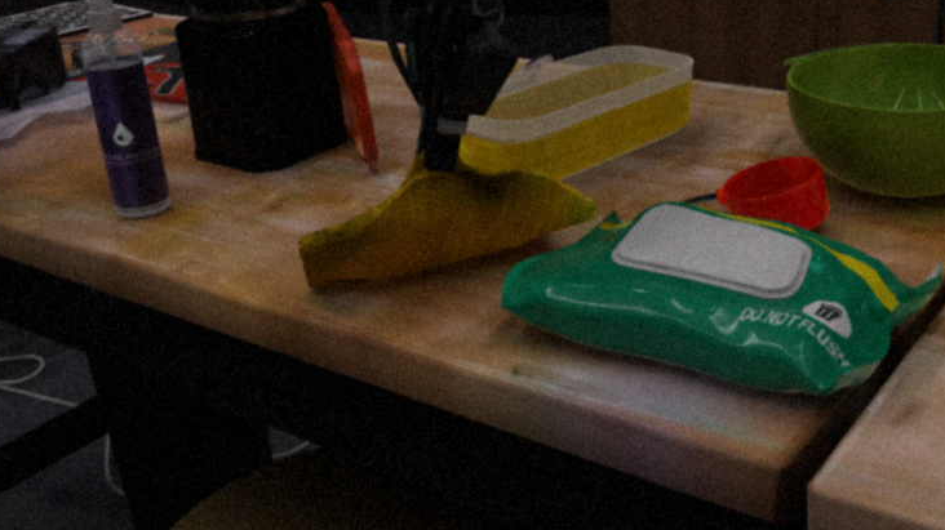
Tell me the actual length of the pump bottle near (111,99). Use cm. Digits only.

15.5

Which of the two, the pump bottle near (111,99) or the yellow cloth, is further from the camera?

pump bottle

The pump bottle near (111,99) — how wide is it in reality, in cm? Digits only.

4.6

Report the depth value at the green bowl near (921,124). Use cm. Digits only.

86.3

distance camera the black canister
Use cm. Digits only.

108.9

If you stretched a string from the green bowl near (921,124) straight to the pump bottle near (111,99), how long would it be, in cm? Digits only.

62.9

